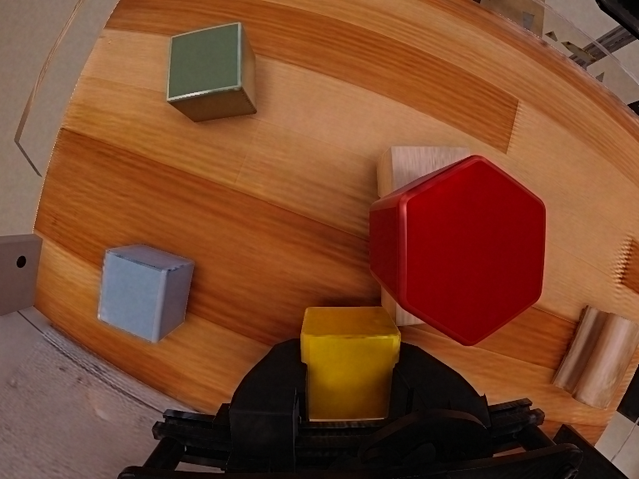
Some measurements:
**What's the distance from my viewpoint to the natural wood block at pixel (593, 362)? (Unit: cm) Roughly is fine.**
12 cm

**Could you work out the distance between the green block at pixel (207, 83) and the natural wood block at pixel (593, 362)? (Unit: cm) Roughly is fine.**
21 cm

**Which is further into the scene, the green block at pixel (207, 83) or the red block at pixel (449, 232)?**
the green block

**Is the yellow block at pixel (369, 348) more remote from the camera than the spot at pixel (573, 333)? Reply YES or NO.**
NO

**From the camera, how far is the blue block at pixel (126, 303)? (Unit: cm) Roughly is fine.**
11 cm

